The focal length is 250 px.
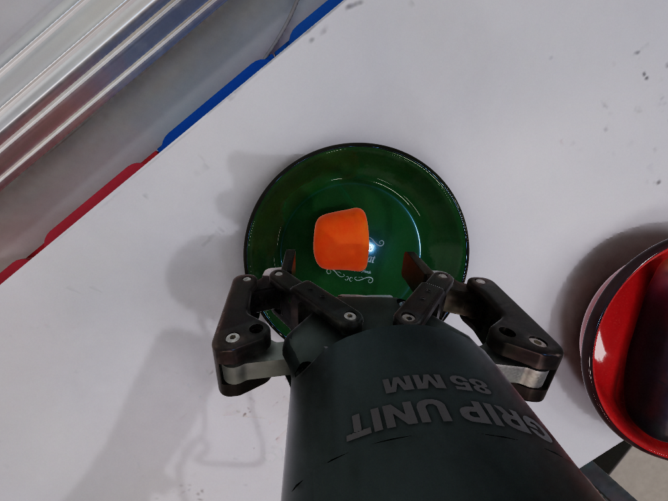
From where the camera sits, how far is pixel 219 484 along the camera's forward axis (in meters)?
0.317

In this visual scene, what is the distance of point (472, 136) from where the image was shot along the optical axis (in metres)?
0.280

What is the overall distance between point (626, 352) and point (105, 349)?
0.602m

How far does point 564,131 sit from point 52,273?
1.941 feet

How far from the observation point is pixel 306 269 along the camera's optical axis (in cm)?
28.1

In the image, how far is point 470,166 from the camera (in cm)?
28.5

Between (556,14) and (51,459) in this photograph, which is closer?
(556,14)

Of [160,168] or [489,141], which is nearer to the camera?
[160,168]

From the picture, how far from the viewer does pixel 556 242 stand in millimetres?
309

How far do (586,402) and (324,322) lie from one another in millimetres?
400

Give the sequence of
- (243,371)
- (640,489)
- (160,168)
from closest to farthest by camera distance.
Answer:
(243,371), (160,168), (640,489)

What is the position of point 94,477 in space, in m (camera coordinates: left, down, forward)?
(0.303, 0.279, 0.299)

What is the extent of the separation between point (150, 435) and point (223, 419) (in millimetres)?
93

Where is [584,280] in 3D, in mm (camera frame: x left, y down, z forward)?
(-274, 29, 320)

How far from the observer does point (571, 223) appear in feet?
1.008

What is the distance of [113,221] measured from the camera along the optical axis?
0.252 metres

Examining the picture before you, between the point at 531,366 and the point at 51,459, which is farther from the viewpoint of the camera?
the point at 51,459

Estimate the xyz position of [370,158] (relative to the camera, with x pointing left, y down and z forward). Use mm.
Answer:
(-31, -95, 248)

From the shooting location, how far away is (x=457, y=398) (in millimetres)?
60

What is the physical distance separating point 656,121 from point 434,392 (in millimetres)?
430

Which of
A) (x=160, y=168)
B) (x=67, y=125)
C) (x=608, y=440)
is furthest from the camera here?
(x=608, y=440)

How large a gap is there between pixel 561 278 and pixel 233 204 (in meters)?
0.380

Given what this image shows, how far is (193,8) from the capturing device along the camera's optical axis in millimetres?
262
